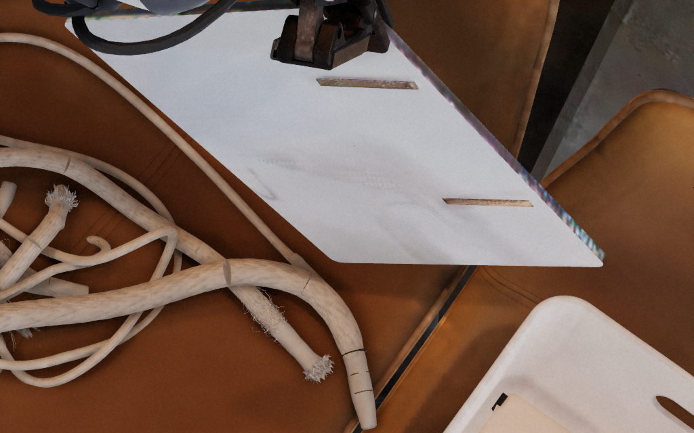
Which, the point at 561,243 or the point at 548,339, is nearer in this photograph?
the point at 561,243

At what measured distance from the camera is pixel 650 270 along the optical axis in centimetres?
157.4

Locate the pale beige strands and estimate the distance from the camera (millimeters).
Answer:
[14, 291], 1638 millimeters

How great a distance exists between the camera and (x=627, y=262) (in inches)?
62.14

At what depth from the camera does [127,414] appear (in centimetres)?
163.8

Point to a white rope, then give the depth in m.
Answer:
[139, 213], 1.678 m

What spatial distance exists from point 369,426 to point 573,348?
15.4 centimetres

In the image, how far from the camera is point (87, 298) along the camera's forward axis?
1.637 metres

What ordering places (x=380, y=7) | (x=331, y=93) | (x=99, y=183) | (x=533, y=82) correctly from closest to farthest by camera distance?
(x=380, y=7)
(x=331, y=93)
(x=533, y=82)
(x=99, y=183)

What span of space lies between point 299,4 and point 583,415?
1.841 ft

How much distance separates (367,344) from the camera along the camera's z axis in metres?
1.649

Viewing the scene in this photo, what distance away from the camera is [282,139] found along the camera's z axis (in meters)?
1.407

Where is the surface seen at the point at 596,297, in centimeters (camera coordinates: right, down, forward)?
(16.5, 5.4, 161.5)

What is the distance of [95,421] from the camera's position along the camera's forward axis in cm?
163.6

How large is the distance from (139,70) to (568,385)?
1.325 ft

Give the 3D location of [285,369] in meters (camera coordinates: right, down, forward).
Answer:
(-0.041, 0.103, 1.644)

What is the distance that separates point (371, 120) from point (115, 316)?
0.358 metres

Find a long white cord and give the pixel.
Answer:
[248,212]

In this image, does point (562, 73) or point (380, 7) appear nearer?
point (380, 7)

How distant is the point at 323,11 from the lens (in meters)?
1.218
